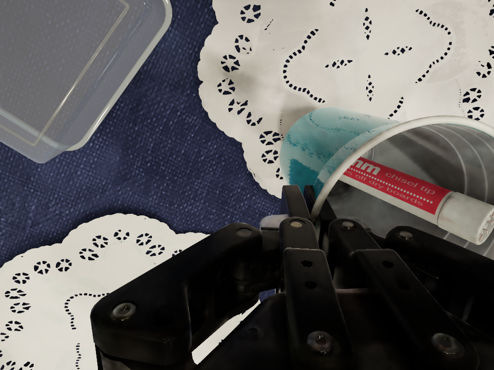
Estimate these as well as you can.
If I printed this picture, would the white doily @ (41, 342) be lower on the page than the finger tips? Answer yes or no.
yes
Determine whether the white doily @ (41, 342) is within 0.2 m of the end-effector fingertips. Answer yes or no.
no
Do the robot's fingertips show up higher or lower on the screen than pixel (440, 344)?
higher
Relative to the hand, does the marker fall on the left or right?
right
